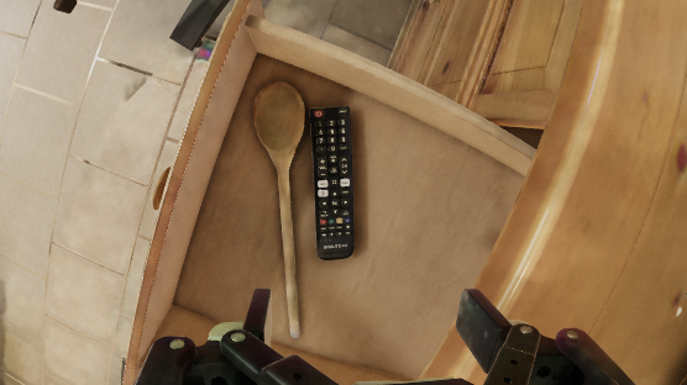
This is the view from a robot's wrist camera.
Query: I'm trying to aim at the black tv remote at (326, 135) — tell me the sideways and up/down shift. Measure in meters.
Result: left 0.003m / up 0.062m
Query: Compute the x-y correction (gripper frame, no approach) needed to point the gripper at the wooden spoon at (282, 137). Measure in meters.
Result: left 0.049m / up 0.059m
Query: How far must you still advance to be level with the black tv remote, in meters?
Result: approximately 0.239m
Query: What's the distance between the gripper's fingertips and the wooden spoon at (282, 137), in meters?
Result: approximately 0.263m
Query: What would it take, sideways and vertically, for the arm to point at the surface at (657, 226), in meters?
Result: right 0.216m / up 0.028m
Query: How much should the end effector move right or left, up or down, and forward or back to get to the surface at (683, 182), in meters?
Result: right 0.244m / up 0.061m / forward 0.015m
